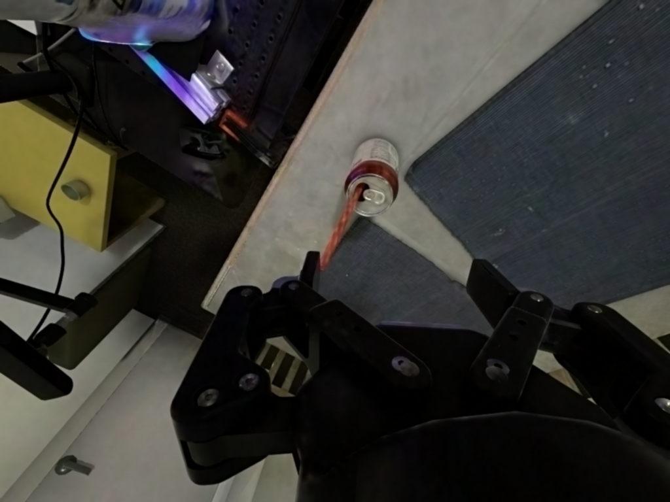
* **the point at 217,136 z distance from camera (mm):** 461
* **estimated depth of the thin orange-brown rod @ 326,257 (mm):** 269
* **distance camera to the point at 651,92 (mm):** 309
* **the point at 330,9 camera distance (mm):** 336
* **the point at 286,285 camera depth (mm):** 116
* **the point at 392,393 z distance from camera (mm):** 71
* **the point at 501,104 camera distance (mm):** 342
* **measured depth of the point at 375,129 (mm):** 389
